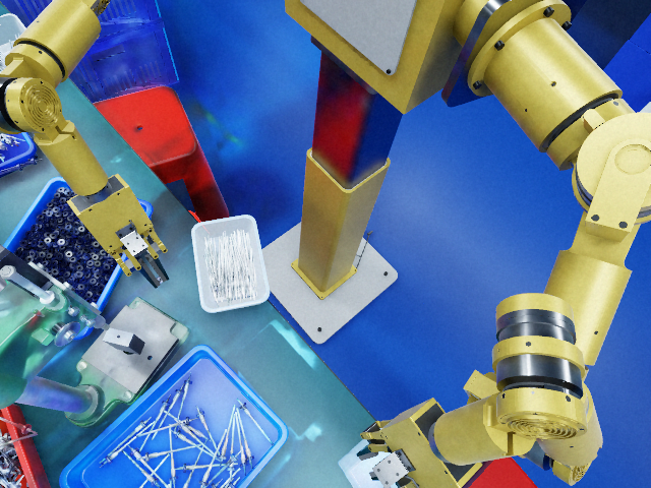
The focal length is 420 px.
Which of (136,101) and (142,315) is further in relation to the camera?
(136,101)

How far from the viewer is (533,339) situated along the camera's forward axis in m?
0.34

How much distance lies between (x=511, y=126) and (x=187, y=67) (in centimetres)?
167.1

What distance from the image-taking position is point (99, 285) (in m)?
0.81

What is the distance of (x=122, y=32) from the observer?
1722 mm

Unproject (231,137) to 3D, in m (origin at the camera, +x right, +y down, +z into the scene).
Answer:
(-0.438, -0.495, 1.971)

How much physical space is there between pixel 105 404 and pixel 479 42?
0.78 metres

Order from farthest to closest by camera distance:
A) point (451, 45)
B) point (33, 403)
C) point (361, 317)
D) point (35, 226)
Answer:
point (361, 317), point (35, 226), point (451, 45), point (33, 403)

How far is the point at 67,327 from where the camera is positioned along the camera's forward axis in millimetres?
491

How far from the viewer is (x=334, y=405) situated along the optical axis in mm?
779

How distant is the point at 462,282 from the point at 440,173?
1.788 ft

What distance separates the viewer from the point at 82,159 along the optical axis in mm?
557

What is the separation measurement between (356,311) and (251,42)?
1.57 metres

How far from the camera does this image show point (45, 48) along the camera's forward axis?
0.54 meters

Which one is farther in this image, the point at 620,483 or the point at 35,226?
the point at 620,483

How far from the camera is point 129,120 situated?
1384mm

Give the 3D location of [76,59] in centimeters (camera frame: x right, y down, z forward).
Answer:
(-34.0, -25.3, 57.9)

